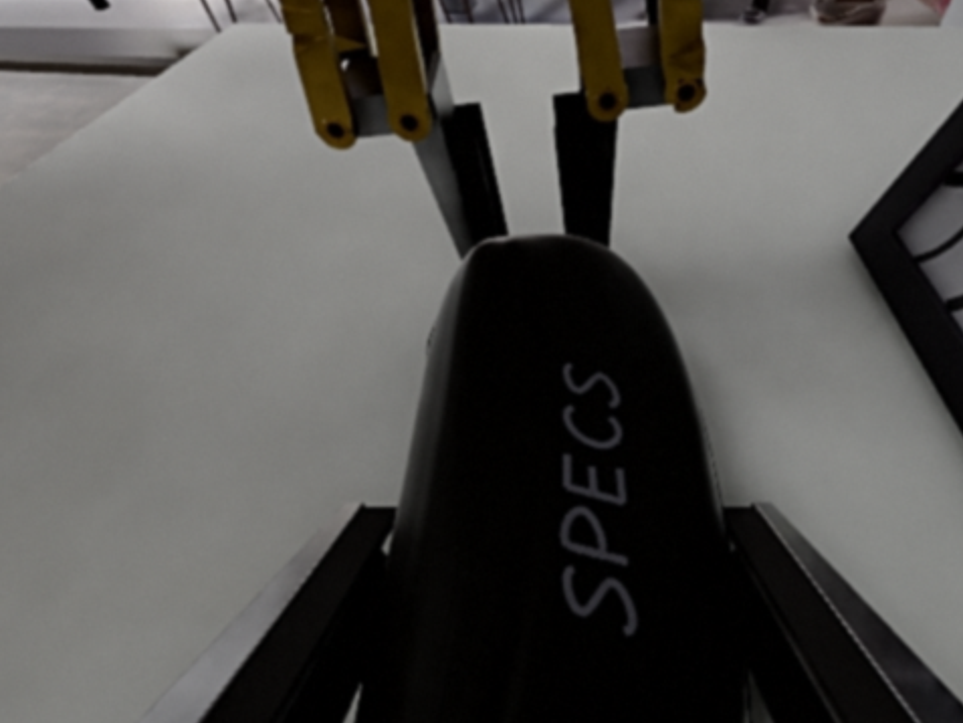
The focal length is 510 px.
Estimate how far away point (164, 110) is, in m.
0.32
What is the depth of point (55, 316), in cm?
21.4
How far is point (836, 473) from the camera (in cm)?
14.3
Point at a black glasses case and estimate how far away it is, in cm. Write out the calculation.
Position in the image: (560, 538)
Edge pixels: (380, 590), (736, 590)
Size in pixels = 736 - 380 = 356 px
Physical size ≈ 6.3 cm
Depth = focal length * physical size / size in pixels = 510 * 6.3 / 356 = 9.0 cm
